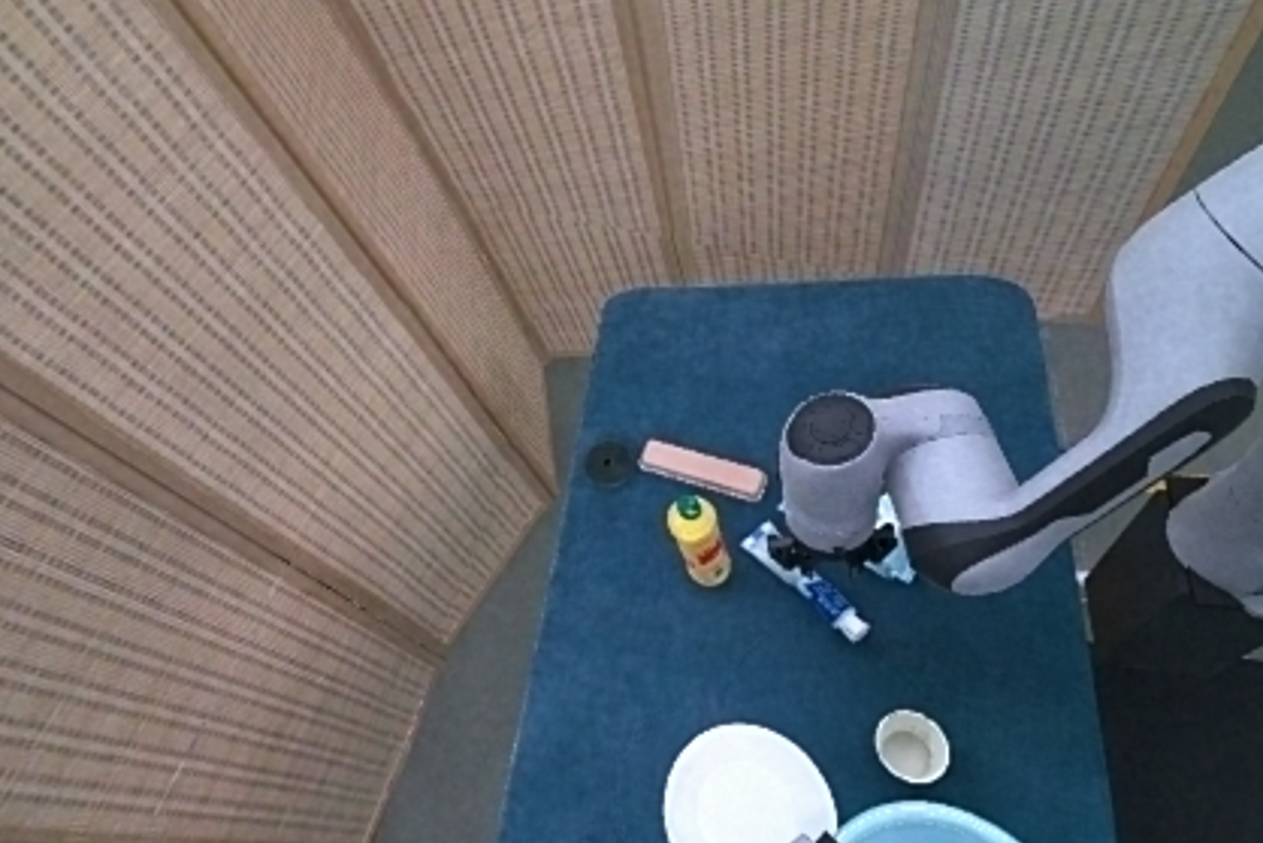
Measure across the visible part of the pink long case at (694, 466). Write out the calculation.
True size ~ 19.3 cm
Edges: (644, 452), (762, 486)
Size in pixels = sqrt((762 - 644)**2 + (486 - 452)**2) = 123 px
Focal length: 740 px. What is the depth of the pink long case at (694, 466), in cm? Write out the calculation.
Depth = focal length * true size / size in pixels = 740 * 19.3 / 123 = 116.1 cm
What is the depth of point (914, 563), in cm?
61.3
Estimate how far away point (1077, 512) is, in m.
0.533
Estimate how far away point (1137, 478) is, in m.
0.509
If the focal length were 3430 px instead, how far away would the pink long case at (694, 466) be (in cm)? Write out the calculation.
Depth = focal length * true size / size in pixels = 3430 * 19.3 / 123 = 538.2 cm
